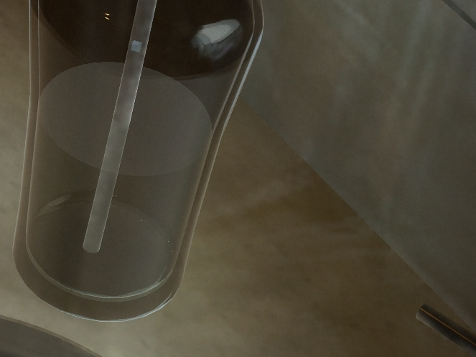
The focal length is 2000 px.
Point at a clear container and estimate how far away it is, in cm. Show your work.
Location: (105, 141)
Opposite edges: (25, 142), (216, 155)
Apparent size = √((216 − 25)² + (155 − 142)²) = 191 px
Physical size ≈ 6.3 cm
Distance = focal length × physical size / apparent size = 2000 × 6.3 / 191 = 66.0 cm
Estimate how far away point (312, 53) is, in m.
0.756
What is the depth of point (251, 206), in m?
0.751
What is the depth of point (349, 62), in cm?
74.0
